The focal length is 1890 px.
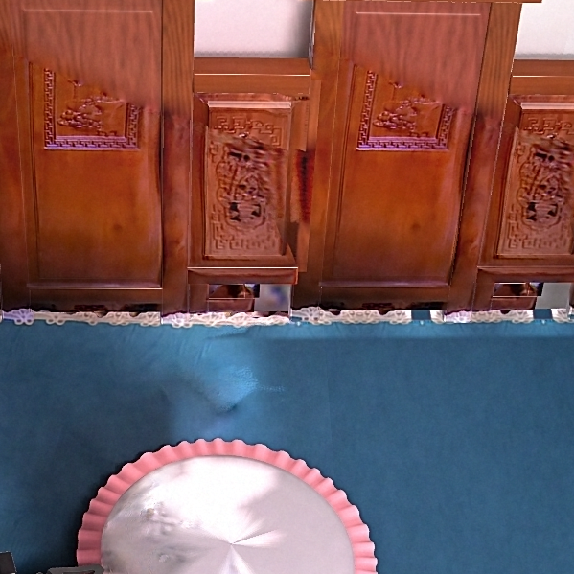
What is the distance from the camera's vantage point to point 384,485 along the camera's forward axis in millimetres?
2870

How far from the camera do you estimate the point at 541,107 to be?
2751 millimetres

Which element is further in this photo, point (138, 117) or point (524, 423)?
point (524, 423)

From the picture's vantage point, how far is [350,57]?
267.9cm

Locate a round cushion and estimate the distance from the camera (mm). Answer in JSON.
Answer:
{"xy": [228, 546], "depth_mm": 2708}

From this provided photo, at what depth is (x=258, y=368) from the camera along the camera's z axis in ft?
9.758

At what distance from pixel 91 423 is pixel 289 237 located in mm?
417

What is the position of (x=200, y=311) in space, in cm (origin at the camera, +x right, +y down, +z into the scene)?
(-13.7, 4.0, 299.9)

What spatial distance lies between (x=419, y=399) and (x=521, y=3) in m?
0.670

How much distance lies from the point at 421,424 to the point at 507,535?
22.6cm

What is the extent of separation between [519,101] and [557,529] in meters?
0.650

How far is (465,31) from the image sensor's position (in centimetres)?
265.5

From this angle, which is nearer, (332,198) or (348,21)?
(348,21)

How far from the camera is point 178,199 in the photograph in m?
2.833

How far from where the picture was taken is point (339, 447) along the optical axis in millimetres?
2902

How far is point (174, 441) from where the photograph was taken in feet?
9.482

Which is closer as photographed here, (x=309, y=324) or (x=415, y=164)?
(x=415, y=164)

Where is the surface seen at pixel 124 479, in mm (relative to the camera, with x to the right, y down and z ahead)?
(-242, 287, 2805)
